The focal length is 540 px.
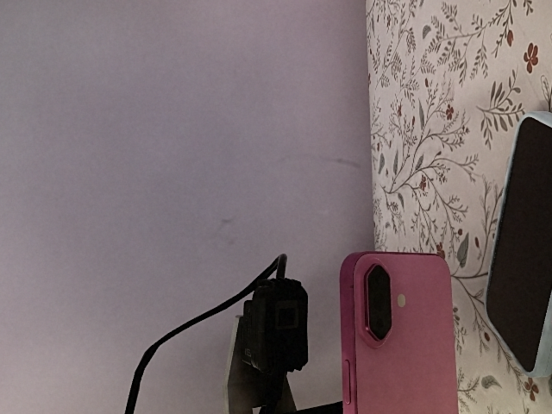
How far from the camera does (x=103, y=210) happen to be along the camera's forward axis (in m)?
0.77

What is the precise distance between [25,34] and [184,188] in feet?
1.03

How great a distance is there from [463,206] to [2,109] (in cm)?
64.8

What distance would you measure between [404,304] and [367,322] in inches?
1.13

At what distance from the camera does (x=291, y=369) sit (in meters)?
0.32

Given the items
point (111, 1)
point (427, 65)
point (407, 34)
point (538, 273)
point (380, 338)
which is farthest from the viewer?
point (111, 1)

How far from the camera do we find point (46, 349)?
0.77 m

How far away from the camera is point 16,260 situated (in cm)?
76.3

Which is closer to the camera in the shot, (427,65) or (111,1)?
(427,65)

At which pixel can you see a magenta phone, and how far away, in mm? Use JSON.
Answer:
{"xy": [376, 311], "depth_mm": 231}

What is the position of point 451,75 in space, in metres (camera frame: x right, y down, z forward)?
(0.149, -0.111, 0.457)

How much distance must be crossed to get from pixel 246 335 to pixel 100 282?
512 millimetres

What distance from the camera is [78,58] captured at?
77.2 centimetres

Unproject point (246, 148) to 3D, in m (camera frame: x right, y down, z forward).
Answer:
(-0.044, -0.086, 0.789)

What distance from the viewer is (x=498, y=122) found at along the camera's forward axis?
37.9 cm

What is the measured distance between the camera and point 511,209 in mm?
342

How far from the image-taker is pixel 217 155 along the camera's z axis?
786 mm

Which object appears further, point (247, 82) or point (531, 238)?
point (247, 82)
